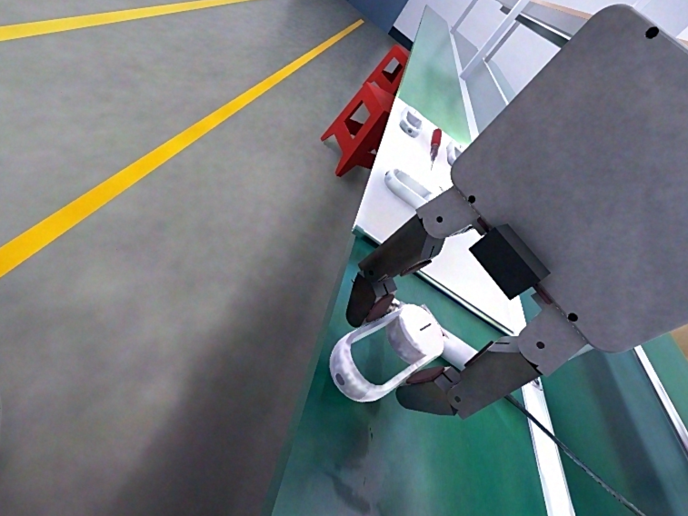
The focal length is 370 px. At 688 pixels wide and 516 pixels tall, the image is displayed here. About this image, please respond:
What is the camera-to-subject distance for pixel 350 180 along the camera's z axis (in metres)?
2.24

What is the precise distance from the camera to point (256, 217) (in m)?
1.57

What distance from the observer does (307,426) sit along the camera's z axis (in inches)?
12.58

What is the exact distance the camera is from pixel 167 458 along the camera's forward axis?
2.902ft

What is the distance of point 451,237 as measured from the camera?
2.264 feet

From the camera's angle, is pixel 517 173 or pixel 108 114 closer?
pixel 517 173

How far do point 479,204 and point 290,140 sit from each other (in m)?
2.04

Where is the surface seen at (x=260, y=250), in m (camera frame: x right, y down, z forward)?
(-0.335, -0.031, 1.469)

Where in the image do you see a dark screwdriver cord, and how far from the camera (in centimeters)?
[513,401], 48.2 centimeters

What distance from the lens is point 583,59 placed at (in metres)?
0.20

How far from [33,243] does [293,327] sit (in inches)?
31.45

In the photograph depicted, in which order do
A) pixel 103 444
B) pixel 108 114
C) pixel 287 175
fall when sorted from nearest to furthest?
pixel 103 444 < pixel 108 114 < pixel 287 175

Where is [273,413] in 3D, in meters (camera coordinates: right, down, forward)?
(-0.210, 0.462, 1.091)

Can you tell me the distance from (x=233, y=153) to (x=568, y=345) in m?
1.76

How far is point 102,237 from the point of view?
1.14 metres

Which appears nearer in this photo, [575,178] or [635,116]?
[635,116]

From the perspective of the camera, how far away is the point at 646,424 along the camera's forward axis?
68.6cm

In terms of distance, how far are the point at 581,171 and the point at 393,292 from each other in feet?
0.59
